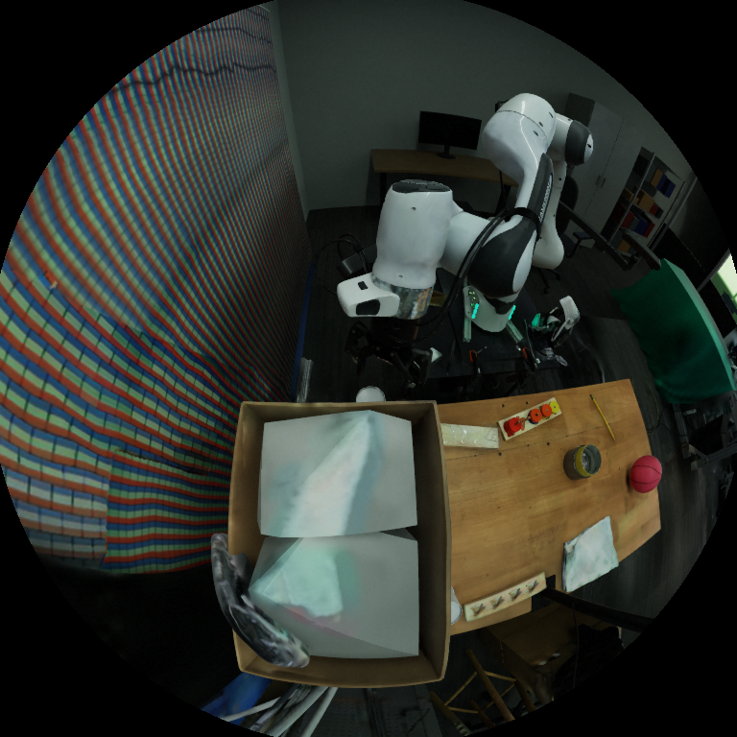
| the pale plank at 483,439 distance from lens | 22 inches |
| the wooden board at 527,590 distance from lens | 15 inches |
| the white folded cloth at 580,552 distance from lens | 16 inches |
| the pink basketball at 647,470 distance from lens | 16 inches |
